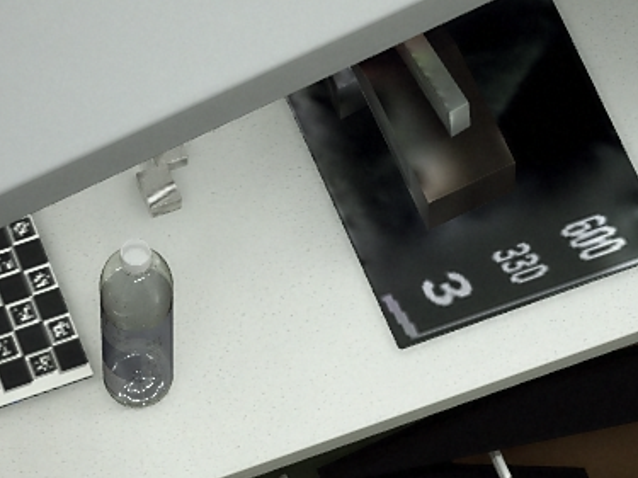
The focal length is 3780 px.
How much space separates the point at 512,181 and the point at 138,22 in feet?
5.236

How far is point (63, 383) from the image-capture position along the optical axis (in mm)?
3883

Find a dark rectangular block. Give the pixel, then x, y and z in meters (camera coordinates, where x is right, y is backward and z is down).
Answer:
(453, 142), at (0.138, -3.888, -0.100)

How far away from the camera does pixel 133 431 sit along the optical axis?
386.8cm

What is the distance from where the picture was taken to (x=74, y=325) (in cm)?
390.8

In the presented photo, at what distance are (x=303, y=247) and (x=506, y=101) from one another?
28.1 cm

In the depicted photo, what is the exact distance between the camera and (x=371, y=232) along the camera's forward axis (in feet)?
13.053

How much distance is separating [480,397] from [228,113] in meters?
1.606

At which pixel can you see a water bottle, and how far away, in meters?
(143, 347), 3.744 meters

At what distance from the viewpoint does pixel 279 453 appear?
12.673 ft

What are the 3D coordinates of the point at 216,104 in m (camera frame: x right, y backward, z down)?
(-0.063, -2.341, -0.083)

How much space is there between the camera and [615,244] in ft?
13.064

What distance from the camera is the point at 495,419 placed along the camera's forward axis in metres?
4.003

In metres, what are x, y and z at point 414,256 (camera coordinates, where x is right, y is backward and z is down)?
(0.100, -3.967, 0.018)

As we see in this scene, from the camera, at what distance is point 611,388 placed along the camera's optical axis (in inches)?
159.68

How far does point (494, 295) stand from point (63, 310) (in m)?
0.448
